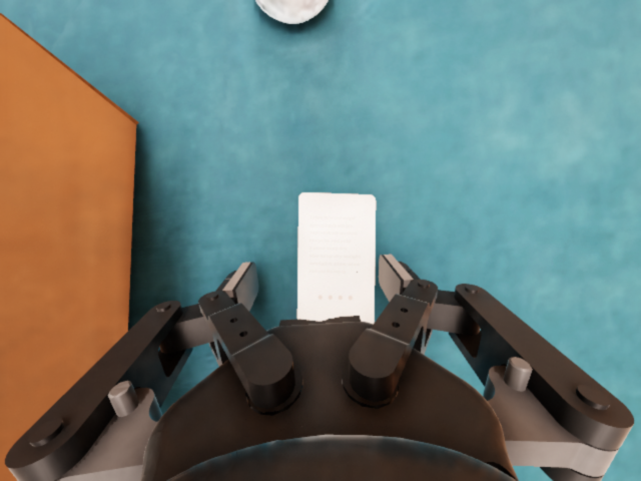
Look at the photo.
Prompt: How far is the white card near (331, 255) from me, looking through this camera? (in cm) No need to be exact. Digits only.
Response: 16

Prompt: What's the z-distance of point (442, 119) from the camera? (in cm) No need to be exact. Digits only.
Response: 17

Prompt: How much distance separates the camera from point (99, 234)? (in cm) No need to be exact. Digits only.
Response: 14

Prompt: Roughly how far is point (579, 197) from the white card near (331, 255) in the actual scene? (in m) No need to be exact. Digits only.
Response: 0.19

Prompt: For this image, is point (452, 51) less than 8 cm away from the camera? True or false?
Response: false

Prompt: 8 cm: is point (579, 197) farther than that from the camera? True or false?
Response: true

